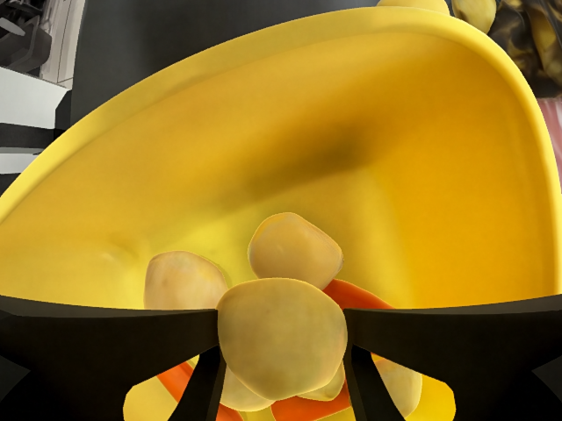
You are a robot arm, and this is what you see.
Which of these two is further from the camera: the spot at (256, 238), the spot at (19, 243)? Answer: spot at (256, 238)
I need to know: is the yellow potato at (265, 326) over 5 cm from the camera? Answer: yes
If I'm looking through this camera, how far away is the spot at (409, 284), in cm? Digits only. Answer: 15.1
